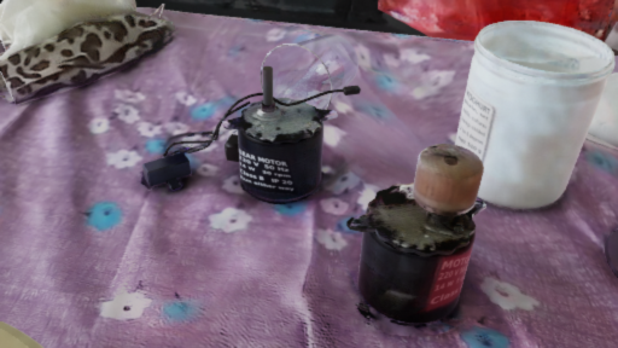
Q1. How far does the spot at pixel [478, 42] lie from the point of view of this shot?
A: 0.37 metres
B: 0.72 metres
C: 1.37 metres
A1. A

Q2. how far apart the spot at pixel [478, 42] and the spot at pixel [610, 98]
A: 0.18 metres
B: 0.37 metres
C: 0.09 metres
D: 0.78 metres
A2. A

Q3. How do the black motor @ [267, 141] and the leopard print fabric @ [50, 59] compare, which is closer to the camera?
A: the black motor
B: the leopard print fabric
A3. A

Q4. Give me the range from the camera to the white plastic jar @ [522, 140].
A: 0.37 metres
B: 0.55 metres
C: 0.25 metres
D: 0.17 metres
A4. A

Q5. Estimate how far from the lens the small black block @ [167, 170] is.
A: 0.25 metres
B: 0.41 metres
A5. B

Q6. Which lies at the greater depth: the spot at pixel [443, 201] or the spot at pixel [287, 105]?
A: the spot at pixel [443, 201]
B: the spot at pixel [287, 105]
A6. B

